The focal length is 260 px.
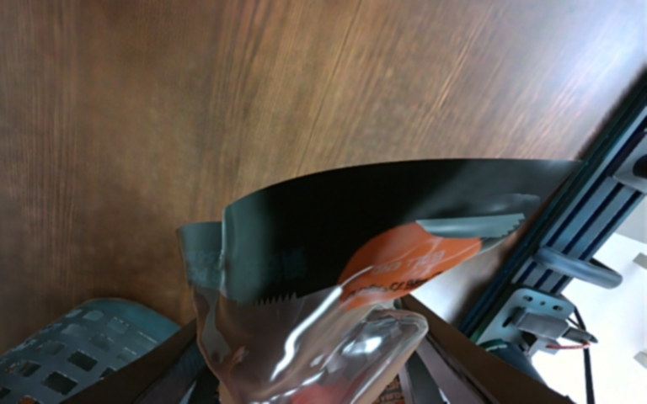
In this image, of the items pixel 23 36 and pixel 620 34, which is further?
pixel 23 36

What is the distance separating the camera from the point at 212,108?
0.257m

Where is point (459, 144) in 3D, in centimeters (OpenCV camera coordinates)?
(13.3, -5.7, 25.7)

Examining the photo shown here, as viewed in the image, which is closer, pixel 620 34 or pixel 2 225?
pixel 620 34

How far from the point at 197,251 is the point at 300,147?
0.741 feet

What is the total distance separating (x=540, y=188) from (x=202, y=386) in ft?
0.293

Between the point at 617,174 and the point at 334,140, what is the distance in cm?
25.8

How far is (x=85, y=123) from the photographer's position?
0.268 m

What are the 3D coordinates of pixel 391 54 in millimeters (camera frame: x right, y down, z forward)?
(60, -131, 233)

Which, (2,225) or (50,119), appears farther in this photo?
(2,225)

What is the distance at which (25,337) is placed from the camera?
1.267 feet

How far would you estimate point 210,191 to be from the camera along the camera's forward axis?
0.946 feet

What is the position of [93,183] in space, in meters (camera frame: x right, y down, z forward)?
(-0.255, -0.020, 0.292)

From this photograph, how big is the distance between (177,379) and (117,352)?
31.5cm

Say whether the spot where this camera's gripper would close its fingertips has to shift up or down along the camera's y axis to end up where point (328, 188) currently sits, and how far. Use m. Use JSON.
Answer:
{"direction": "up", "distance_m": 0.039}

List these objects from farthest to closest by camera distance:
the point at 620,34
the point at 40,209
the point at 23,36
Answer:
the point at 40,209, the point at 23,36, the point at 620,34

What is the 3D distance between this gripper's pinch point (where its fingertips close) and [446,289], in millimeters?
282

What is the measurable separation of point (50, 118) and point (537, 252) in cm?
51.4

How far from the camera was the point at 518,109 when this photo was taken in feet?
0.799

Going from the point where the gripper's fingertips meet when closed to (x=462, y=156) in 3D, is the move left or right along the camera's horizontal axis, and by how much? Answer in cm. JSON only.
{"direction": "right", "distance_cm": 14.1}

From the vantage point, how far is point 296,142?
0.265 m

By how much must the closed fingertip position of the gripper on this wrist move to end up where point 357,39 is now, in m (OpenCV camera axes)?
(0.032, -0.180, 0.138)

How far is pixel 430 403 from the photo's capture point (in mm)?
70

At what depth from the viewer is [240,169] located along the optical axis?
10.93 inches

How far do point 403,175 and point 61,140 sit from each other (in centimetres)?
38.3

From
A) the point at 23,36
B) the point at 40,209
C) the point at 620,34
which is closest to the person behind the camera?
the point at 620,34

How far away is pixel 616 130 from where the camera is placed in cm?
24.1
